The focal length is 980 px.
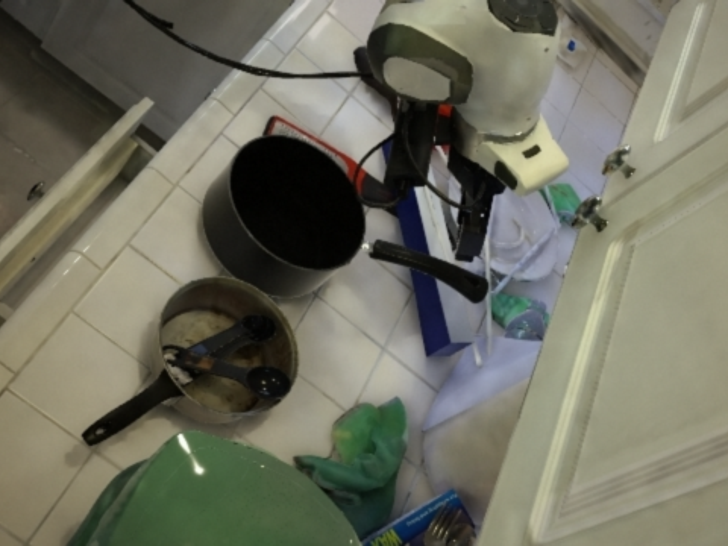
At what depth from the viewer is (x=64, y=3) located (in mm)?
2082

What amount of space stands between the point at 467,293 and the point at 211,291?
0.320m

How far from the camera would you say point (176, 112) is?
218.4cm

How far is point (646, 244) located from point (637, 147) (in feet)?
0.619

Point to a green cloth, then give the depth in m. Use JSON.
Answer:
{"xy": [370, 492], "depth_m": 1.115}

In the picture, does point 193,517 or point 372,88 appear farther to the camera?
point 372,88

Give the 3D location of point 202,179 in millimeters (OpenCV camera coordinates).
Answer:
(-197, -114, 1213)

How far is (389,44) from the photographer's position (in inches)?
35.80

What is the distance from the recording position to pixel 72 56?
217.7 cm

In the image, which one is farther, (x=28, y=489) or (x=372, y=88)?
(x=372, y=88)

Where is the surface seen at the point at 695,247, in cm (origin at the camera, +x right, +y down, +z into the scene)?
(20.1, -1.5, 59.0)

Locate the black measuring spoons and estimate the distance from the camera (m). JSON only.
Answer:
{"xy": [205, 357], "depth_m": 1.063}

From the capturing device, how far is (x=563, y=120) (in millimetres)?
1704

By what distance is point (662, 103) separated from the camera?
2.749 ft

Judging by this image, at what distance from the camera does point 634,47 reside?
1874 mm

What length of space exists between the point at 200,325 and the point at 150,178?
0.191 meters

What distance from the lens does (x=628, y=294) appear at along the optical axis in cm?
62.4

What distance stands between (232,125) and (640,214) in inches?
27.94

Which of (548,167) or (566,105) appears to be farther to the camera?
(566,105)
